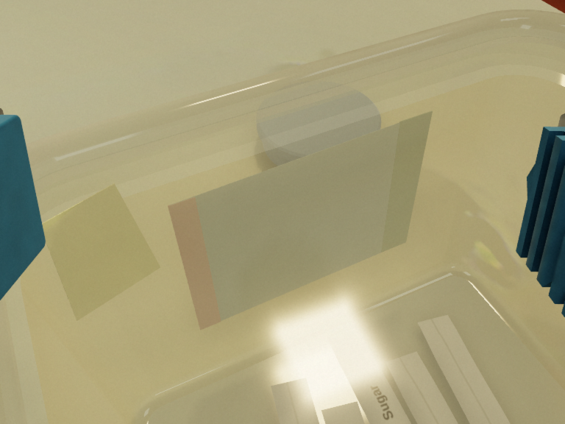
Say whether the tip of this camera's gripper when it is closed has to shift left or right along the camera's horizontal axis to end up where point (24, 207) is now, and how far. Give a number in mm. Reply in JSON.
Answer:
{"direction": "left", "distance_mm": 37}

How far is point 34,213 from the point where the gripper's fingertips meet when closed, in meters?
0.037

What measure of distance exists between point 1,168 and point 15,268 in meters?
0.014

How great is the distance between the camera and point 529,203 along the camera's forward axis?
81 mm

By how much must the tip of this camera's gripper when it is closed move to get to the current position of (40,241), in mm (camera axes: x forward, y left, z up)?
(3, 37, -9)

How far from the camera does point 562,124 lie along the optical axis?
0.256 feet

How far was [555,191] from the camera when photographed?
0.074 metres

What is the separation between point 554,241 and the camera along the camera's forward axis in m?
0.073

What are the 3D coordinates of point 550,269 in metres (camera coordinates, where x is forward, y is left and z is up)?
(0.075, -0.036, -0.008)

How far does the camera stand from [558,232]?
72mm

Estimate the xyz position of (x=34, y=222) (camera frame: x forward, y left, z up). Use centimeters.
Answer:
(8.3, 3.7, -0.2)

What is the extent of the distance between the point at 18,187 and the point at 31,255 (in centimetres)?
1.1

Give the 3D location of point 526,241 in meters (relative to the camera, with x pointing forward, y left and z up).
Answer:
(0.082, -0.037, -0.004)

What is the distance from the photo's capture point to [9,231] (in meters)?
0.076

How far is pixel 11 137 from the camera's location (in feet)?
0.248

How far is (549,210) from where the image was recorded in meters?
0.076

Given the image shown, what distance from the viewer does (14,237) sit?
0.252 ft
